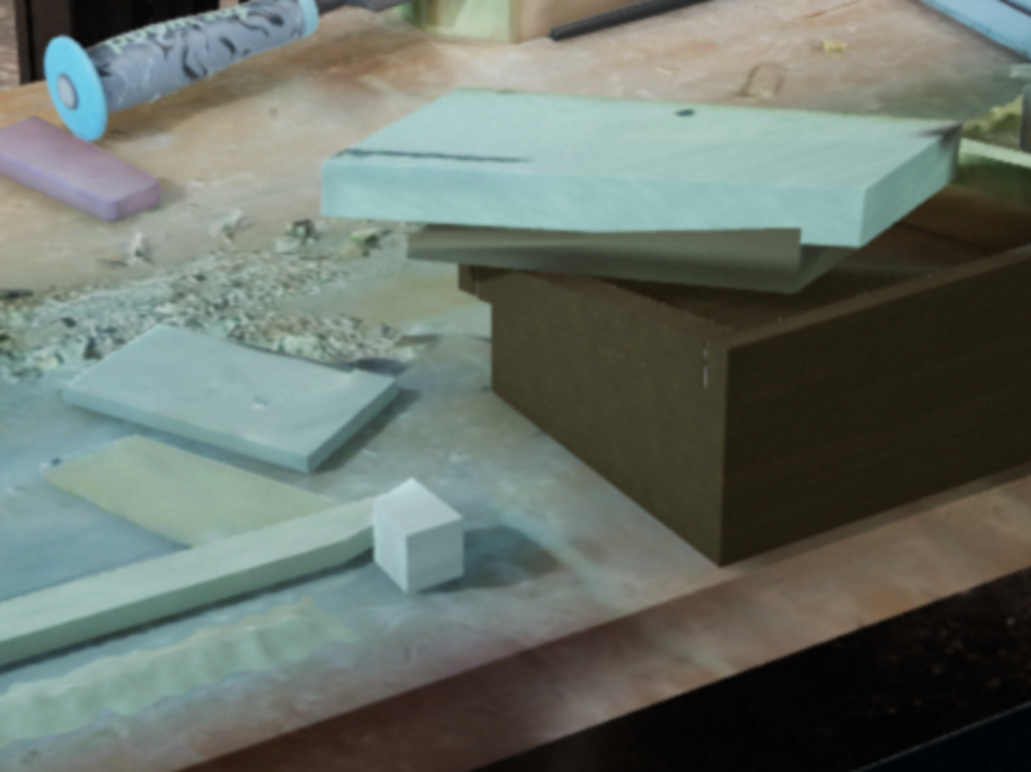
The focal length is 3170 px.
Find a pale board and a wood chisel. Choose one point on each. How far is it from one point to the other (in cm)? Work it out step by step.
Pale board: pixel (463, 156), depth ≈ 123.9 cm
Wood chisel: pixel (126, 75), depth ≈ 148.7 cm
Offset in the image plane ≈ 17.8 cm
Depth offset = 148.7 − 123.9 = 24.8 cm
Total distance = √(offset in the image plane² + depth offset²) = √(17.8² + 24.8²) = 30.5 cm
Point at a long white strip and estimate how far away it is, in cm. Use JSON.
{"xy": [202, 571], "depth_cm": 114.1}
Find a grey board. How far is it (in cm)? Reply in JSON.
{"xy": [238, 389], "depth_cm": 126.7}
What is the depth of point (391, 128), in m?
1.281
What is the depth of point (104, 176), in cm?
143.3
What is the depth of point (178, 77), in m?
1.506
